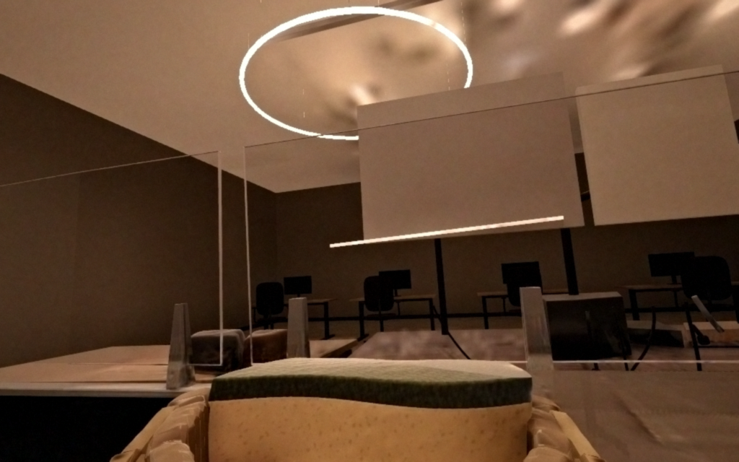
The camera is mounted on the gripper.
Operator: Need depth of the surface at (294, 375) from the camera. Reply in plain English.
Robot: It's 11.7 cm away.
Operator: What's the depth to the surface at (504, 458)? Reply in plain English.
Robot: Roughly 9.3 cm.
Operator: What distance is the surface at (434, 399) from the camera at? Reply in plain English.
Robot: Estimated at 9.7 cm.
